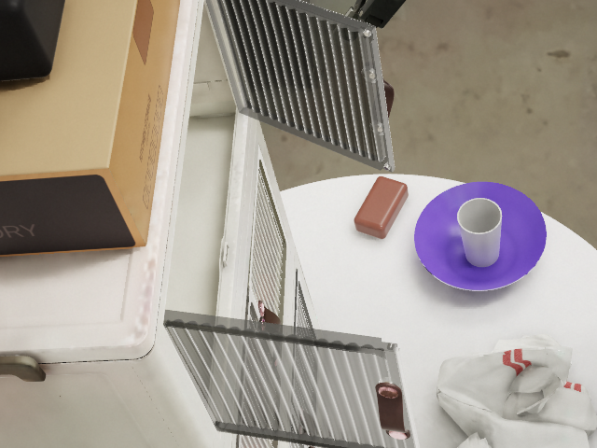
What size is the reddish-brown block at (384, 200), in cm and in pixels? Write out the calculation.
Actual size ≈ 10.2 cm
Edges: (366, 234), (396, 180)
Apparent size = √((396 - 366)² + (234 - 180)²) = 62 px
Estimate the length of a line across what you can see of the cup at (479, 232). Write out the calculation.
Actual size ≈ 6.0 cm
Edges: (460, 232), (500, 232)
Apparent size = 500 - 460 = 40 px
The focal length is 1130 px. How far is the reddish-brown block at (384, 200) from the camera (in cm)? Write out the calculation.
Depth = focal length · actual size / apparent size = 1130 · 10.2 / 62 = 185.9 cm
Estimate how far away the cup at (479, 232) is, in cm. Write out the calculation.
Depth = focal length · actual size / apparent size = 1130 · 6.0 / 40 = 169.5 cm
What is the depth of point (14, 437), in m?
0.950
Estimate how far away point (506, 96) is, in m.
2.912
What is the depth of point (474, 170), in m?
2.793
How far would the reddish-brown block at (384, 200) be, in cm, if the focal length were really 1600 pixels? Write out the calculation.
Depth = focal length · actual size / apparent size = 1600 · 10.2 / 62 = 263.2 cm
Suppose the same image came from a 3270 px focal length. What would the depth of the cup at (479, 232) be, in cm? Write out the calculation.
Depth = focal length · actual size / apparent size = 3270 · 6.0 / 40 = 490.5 cm
